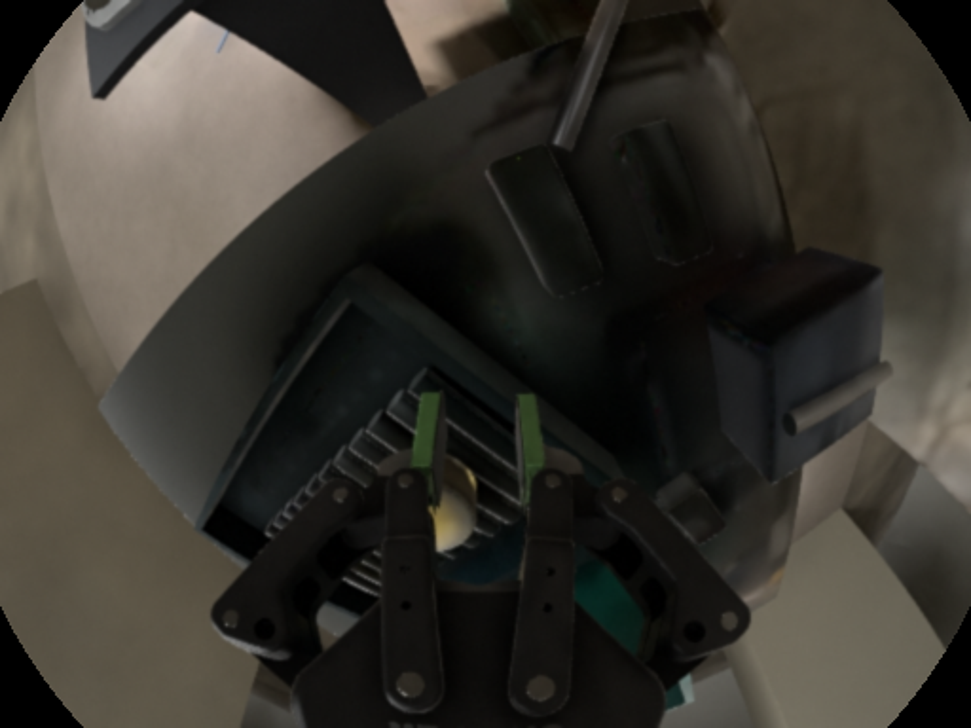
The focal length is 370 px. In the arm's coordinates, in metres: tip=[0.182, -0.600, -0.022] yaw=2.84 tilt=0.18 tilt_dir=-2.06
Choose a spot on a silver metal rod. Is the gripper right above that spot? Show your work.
Silver metal rod: pixel (569, 127)
Spot straight below the gripper: (477, 341)
Gap right in the picture ≈ 0.047 m
Gap up in the picture ≈ 0.119 m
Picture right, in the arm's axes = (cos(yaw), sin(yaw)) = (cos(2.84), sin(2.84)) = (-0.955, 0.297)
Picture up, in the arm's axes = (-sin(yaw), cos(yaw)) = (-0.297, -0.955)
Move = gap right * picture right + gap up * picture up = 0.047 * (-0.955, 0.297) + 0.119 * (-0.297, -0.955) = (-0.080, -0.100) m
New position = tip + move = (0.182, -0.600) + (-0.080, -0.100) = (0.102, -0.700) m
Distance to move = sqrt((-0.080)^2 + (-0.100)^2) = 0.128 m
Lined up (within 0.02 m)? 0.128 >= 0.02, so no
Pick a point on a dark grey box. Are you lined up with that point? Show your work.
Dark grey box: pixel (825, 336)
Spot straight below the gripper: (477, 341)
Gap right in the picture ≈ 0.190 m
Gap up in the picture ≈ 0.030 m
Picture right, in the arm's axes = (cos(yaw), sin(yaw)) = (cos(2.84), sin(2.84)) = (-0.955, 0.297)
Picture up, in the arm's axes = (-sin(yaw), cos(yaw)) = (-0.297, -0.955)
Move = gap right * picture right + gap up * picture up = 0.190 * (-0.955, 0.297) + 0.030 * (-0.297, -0.955) = (-0.190, 0.028) m
New position = tip + move = (0.182, -0.600) + (-0.190, 0.028) = (-0.008, -0.572) m
Distance to move = sqrt((-0.190)^2 + 0.028^2) = 0.192 m
Lined up (within 0.02 m)? 0.192 >= 0.02, so no
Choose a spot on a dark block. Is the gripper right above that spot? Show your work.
Dark block: pixel (651, 169)
Spot straight below the gripper: (477, 341)
Gap right in the picture ≈ 0.086 m
Gap up in the picture ≈ 0.100 m
Picture right, in the arm's axes = (cos(yaw), sin(yaw)) = (cos(2.84), sin(2.84)) = (-0.955, 0.297)
Picture up, in the arm's axes = (-sin(yaw), cos(yaw)) = (-0.297, -0.955)
Move = gap right * picture right + gap up * picture up = 0.086 * (-0.955, 0.297) + 0.100 * (-0.297, -0.955) = (-0.112, -0.070) m
New position = tip + move = (0.182, -0.600) + (-0.112, -0.070) = (0.070, -0.670) m
Distance to move = sqrt((-0.112)^2 + (-0.070)^2) = 0.132 m
Lined up (within 0.02 m)? 0.132 >= 0.02, so no
